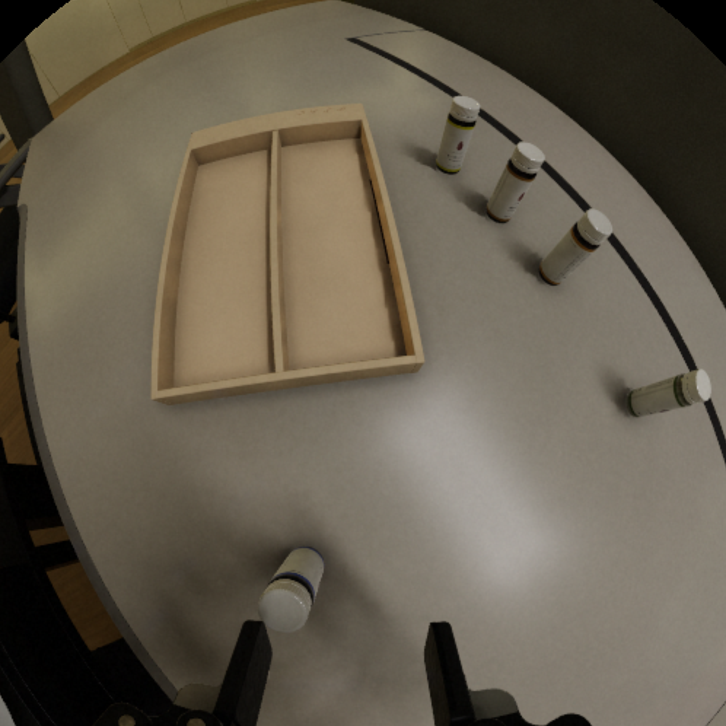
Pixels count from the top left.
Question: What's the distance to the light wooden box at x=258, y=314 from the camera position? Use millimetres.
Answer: about 232 millimetres

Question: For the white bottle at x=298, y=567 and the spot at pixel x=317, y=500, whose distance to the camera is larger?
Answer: the spot at pixel x=317, y=500

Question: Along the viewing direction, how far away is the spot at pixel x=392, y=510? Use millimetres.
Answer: about 200 millimetres

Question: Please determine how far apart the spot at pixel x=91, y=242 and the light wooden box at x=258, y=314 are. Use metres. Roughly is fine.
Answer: about 0.23 metres

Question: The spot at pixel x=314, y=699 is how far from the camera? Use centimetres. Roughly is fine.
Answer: about 16 centimetres

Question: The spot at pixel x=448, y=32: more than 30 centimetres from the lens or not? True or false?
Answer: true

